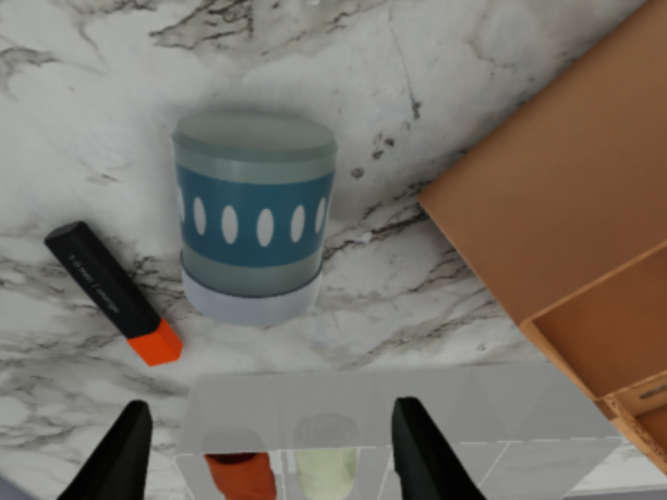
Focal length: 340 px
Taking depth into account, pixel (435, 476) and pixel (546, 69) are sixteen centimetres apart.
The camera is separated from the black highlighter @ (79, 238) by fifteen centimetres.
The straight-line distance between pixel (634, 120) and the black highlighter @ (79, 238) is twenty-two centimetres.
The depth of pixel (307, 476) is twenty-eight centimetres.
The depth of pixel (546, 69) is sixteen centimetres.
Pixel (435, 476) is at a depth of eight centimetres.
